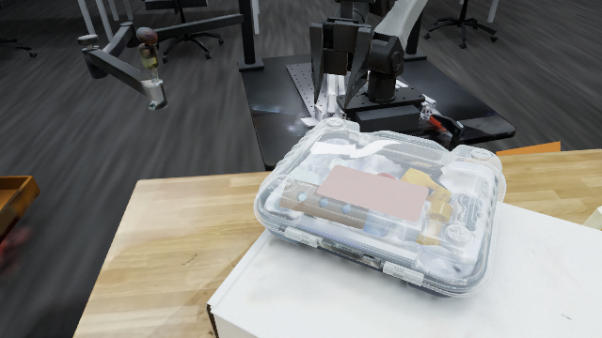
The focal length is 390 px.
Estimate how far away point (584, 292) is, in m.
0.438
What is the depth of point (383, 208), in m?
0.438
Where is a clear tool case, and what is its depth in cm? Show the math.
Location: (391, 228)
Opposite edges: (263, 180), (497, 231)
Size in the image = sqrt((497 - 263)**2 + (231 - 180)**2) = 239 px
Physical size ~ 27.5 cm
Depth = focal length * physical size / size in the image = 390 * 27.5 / 239 = 44.9 cm
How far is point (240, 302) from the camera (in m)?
0.441
